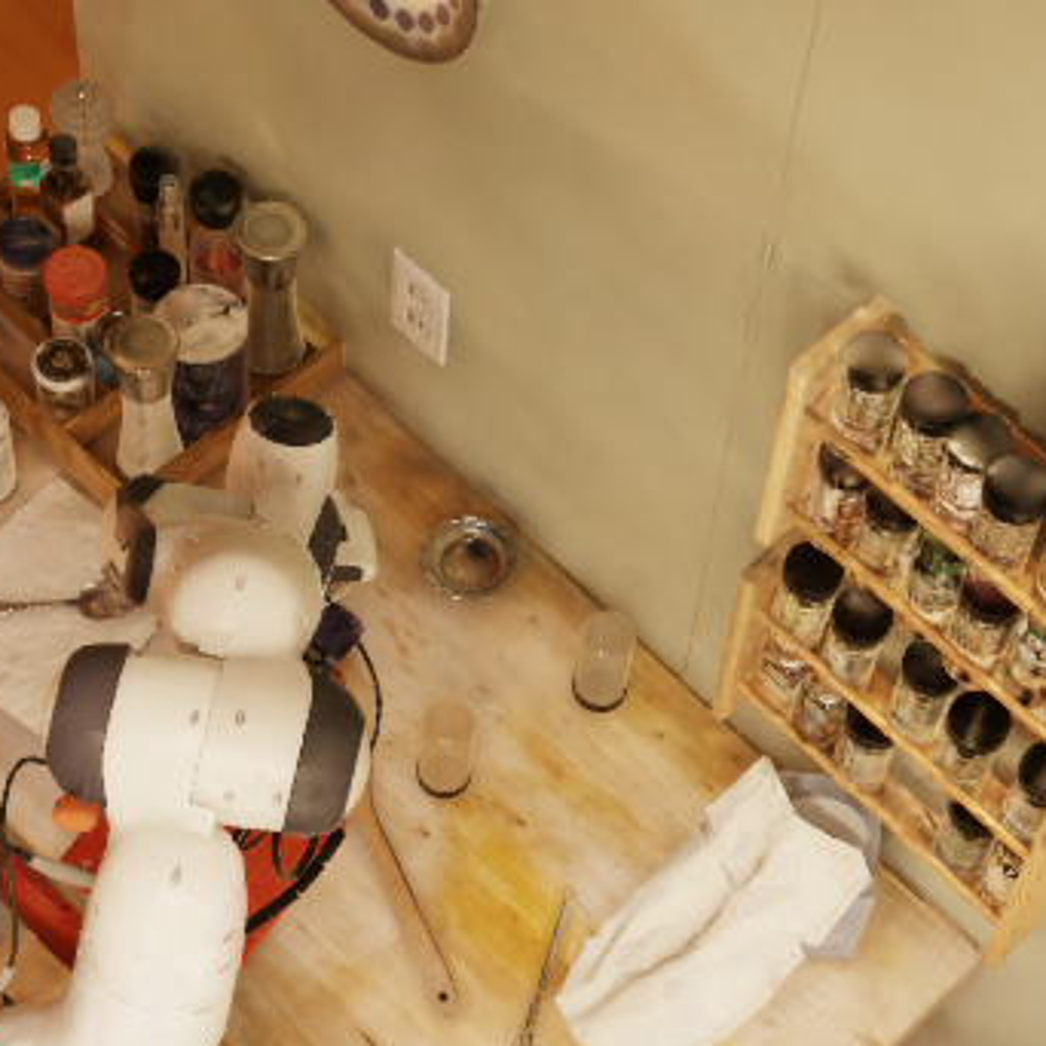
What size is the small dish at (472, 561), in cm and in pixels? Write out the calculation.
Physical span ≈ 9.3 cm
Edges: (419, 556), (519, 556)
Span in the image = 519 - 419 = 100 px
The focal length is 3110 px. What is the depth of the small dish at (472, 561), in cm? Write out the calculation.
Depth = focal length · physical span / span in the image = 3110 · 9.3 / 100 = 289.2 cm
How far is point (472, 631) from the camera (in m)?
2.86
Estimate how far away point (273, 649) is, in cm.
212.0
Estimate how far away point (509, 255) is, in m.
2.60
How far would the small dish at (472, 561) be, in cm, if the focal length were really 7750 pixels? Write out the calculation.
Depth = focal length · physical span / span in the image = 7750 · 9.3 / 100 = 720.8 cm
